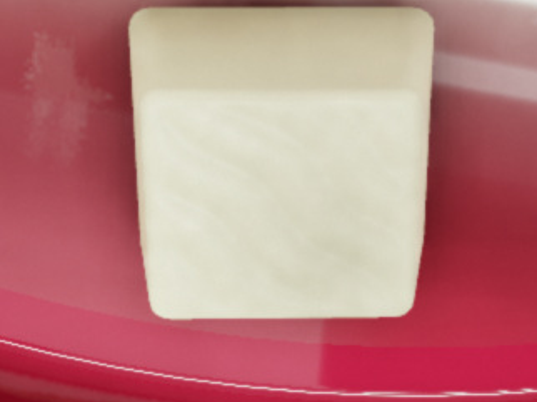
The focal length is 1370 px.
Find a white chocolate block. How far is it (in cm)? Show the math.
Position in the image: (244, 164)
Edges: (281, 8), (281, 318)
Apparent size = 318 - 8 = 310 px
Actual size ~ 2.8 cm
Depth = focal length * actual size / apparent size = 1370 * 2.8 / 310 = 12.4 cm
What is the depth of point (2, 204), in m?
0.13
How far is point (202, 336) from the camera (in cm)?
14.0
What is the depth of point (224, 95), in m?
0.11
